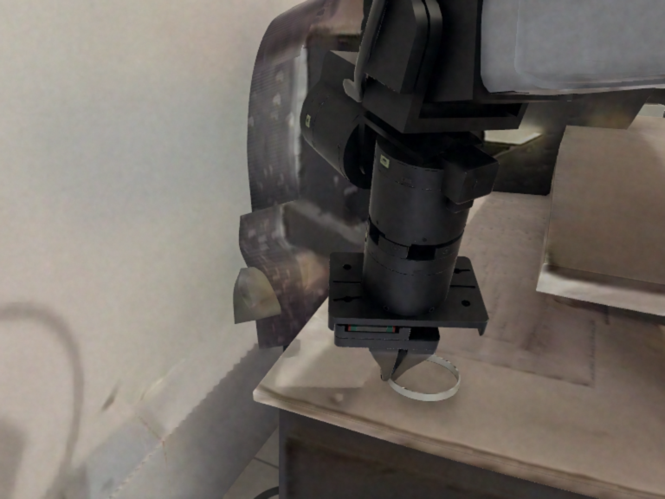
Of the off-white ring at (x=439, y=359) and the point at (x=424, y=181), which has the smaller depth?
point at (x=424, y=181)
how far apart the off-white ring at (x=439, y=359) and the point at (x=424, y=181)
Use centimeters. Number only.
20.9
Would the point at (x=192, y=114) be more than 100 cm from the camera in this shot?
No
